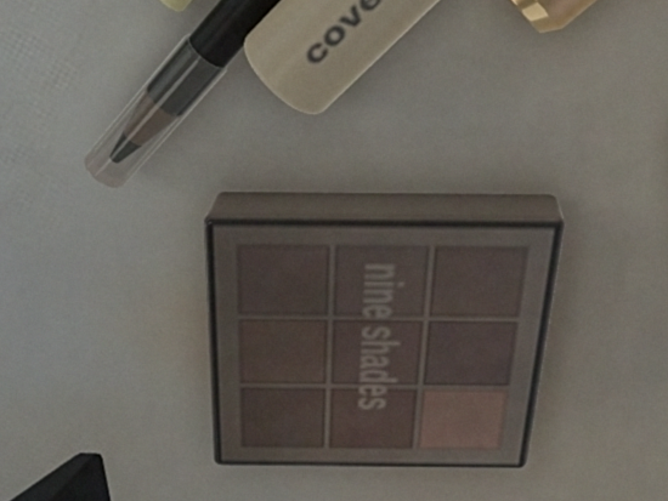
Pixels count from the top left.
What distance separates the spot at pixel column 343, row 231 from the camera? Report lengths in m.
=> About 0.147 m.
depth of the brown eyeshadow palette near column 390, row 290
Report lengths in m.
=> About 0.152 m.
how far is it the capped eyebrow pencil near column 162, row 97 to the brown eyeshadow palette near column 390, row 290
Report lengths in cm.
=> About 5.2 cm.
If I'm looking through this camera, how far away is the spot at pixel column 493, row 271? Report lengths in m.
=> About 0.149 m.
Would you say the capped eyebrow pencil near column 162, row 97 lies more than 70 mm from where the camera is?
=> Yes.
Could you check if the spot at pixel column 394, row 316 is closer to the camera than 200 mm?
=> Yes.
